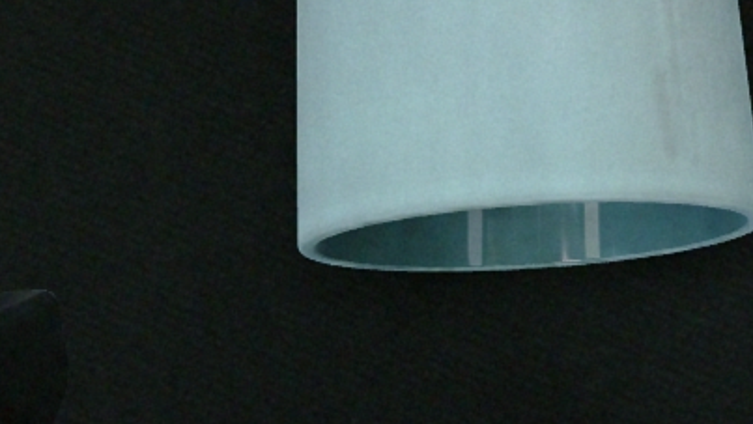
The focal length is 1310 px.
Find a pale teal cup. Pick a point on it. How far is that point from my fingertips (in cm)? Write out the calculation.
Where the fingertips would meet: pixel (504, 324), depth ≈ 12.6 cm
Pale teal cup: pixel (471, 118), depth ≈ 17.0 cm
Ahead = object depth - fingertip depth = 17.0 - 12.6 = 4.4 cm
Right of the fingertips ≈ -0.5 cm
Down from the fingertips ≈ -2.2 cm
Distance = sqrt(ahead^2 + right^2 + down^2) = sqrt(4.4^2 + (-0.5)^2 + (-2.2)^2) = 4.9 cm
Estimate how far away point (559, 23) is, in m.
0.172
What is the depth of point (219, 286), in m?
0.238
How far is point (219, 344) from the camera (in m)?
0.236
